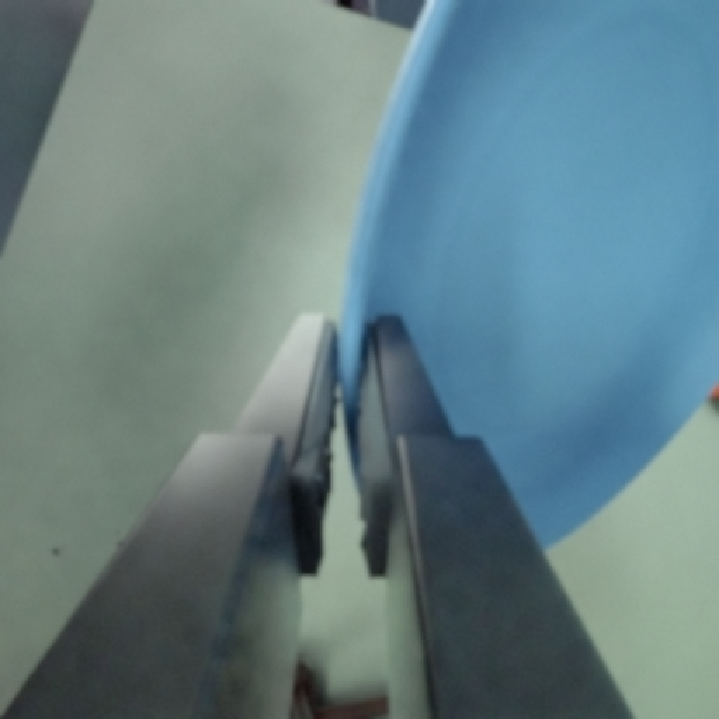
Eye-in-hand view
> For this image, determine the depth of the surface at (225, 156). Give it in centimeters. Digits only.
36.6
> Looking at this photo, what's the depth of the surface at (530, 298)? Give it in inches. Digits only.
4.2
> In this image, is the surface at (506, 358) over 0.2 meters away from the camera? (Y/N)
N.
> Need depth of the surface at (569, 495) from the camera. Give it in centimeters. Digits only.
15.2
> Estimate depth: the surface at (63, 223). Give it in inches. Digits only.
11.8
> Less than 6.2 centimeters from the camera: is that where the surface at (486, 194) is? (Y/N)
N.
